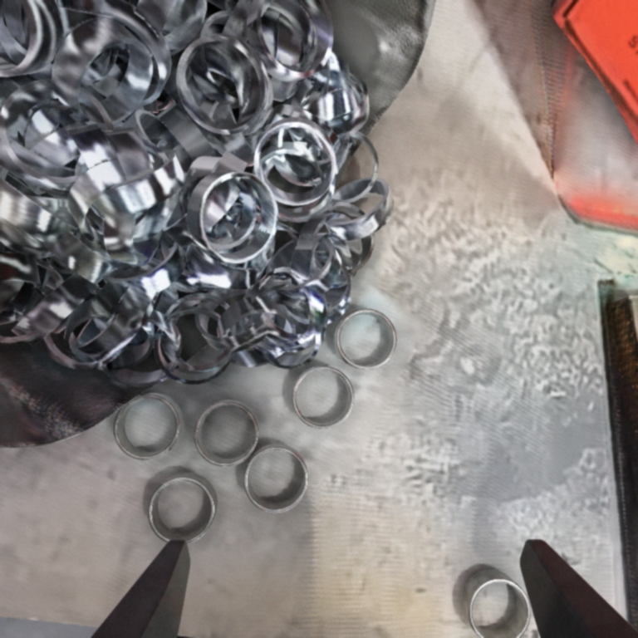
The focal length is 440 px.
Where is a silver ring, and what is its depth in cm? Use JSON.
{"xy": [267, 198], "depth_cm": 22.6}
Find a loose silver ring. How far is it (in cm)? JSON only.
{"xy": [373, 313], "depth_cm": 27.7}
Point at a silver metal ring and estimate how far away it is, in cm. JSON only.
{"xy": [252, 495], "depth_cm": 26.1}
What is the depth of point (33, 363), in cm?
22.3
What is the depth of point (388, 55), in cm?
24.4
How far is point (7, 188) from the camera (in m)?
0.183
